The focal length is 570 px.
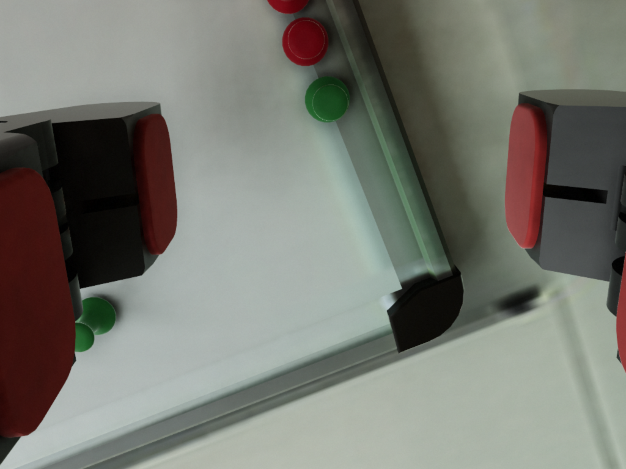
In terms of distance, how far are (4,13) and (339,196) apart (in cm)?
12.8

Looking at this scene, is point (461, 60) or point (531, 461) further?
point (531, 461)

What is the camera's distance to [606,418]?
0.263m

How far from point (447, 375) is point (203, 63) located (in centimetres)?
16.7

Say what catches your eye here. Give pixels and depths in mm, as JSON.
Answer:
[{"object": "red pin magnet", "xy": [297, 38], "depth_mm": 172}, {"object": "green pin magnet", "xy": [332, 91], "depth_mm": 177}]

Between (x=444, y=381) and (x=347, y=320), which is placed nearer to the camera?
(x=347, y=320)

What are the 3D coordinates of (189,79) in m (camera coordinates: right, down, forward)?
(-0.042, -0.053, 0.195)

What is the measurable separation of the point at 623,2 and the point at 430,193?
99 millimetres

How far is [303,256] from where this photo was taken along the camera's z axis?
215 mm

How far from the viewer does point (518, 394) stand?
0.845ft

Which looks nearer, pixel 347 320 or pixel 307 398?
pixel 347 320

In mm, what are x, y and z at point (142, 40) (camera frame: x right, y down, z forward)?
(-57, -65, 191)

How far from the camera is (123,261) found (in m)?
0.134

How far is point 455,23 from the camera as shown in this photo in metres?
0.212

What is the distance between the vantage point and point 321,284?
21.8cm

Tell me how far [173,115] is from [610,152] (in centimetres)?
13.9

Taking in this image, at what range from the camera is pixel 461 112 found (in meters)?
0.221

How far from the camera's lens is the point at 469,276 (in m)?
0.241
